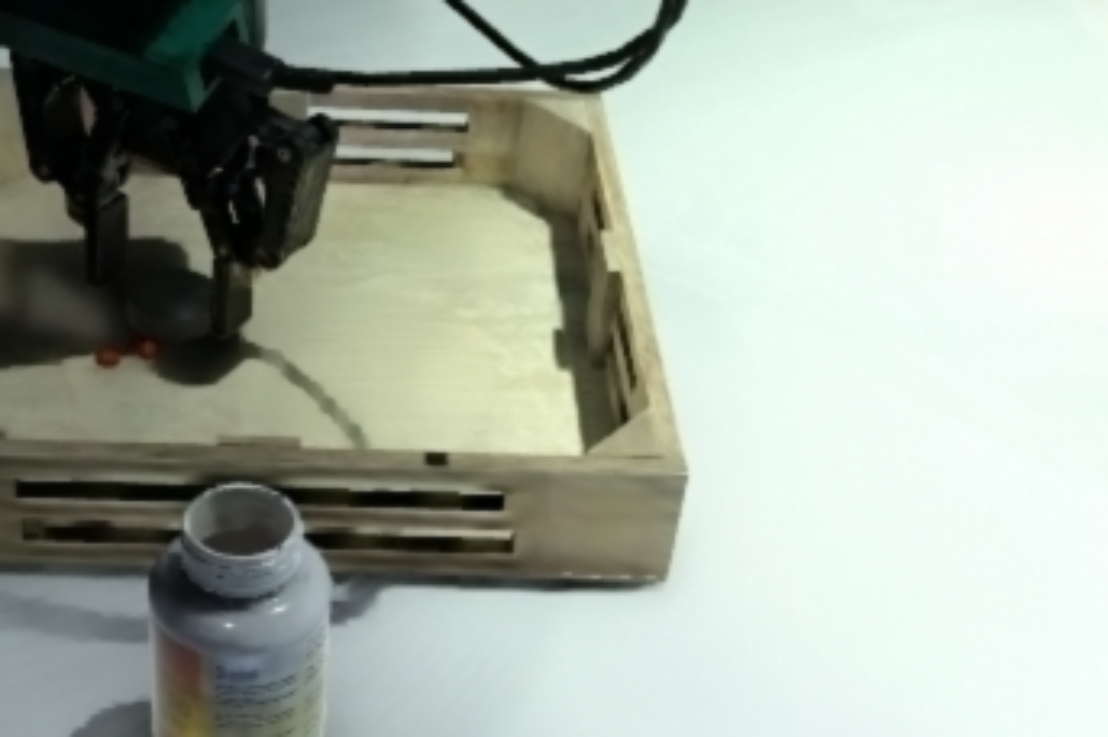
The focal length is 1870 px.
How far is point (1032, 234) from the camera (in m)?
0.890
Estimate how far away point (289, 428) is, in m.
0.743
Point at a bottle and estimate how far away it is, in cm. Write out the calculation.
Position in the image: (237, 564)
Edge pixels: (152, 641), (328, 641)
Apparent size = 328 - 152 = 176 px
True size ≈ 5.4 cm
Depth = focal length * true size / apparent size = 1870 * 5.4 / 176 = 57.4 cm
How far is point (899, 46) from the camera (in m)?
1.038
